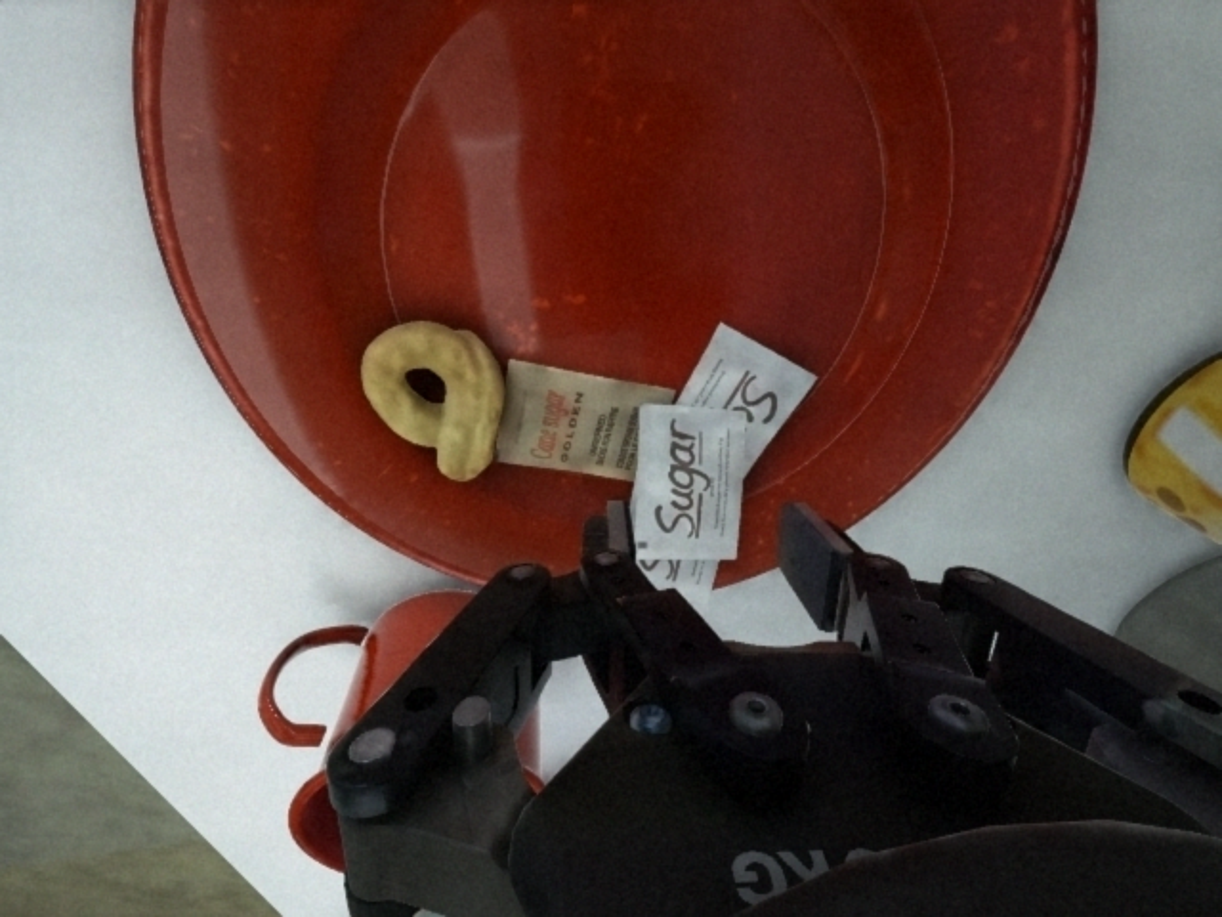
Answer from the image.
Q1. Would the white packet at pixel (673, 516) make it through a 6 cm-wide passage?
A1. Yes.

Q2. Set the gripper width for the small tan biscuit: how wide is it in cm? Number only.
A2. 4.8

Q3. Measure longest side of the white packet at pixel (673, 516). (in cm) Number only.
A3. 6.2

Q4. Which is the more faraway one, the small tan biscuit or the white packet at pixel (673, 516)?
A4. white packet

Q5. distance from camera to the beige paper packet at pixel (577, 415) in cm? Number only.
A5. 19.5

